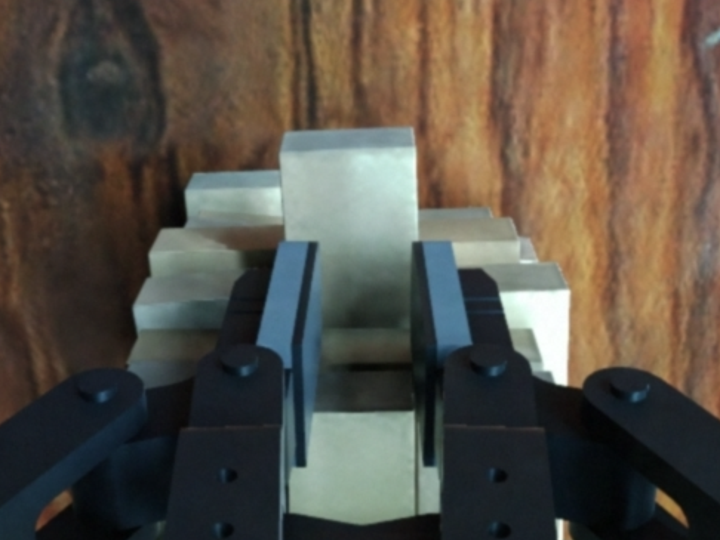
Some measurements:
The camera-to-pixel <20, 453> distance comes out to 0.135 m.
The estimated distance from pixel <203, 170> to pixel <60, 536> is 0.139 m.
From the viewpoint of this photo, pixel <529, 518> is 0.116 m away.
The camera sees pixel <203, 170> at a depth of 0.275 m.
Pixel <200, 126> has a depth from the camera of 0.270 m.
